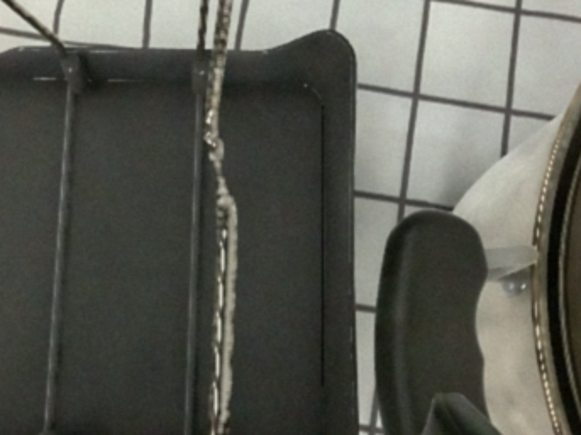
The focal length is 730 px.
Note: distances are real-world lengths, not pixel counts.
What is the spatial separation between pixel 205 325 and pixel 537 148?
0.390 ft

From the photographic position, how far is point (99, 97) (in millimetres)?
262

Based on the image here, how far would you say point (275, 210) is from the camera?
0.260 meters

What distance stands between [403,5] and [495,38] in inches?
1.64

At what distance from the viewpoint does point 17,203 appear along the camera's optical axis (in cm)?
24.8

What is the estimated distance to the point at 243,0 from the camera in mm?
332

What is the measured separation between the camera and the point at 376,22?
33.7 centimetres

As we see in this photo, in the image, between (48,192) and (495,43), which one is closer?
(48,192)

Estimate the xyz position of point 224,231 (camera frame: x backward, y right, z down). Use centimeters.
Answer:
(-10.4, -1.0, 0.2)

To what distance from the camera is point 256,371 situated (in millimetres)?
245

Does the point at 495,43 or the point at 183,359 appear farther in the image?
the point at 495,43

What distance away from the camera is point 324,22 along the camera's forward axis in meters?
0.334

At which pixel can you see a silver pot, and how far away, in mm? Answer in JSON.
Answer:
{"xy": [439, 322], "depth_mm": 147}

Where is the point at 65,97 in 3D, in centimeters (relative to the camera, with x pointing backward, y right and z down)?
(-26.1, -8.2, -4.4)

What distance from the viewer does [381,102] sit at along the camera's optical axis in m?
0.327

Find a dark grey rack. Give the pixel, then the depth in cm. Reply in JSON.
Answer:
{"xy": [204, 251], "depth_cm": 25.3}

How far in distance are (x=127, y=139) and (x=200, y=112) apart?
1.10 inches
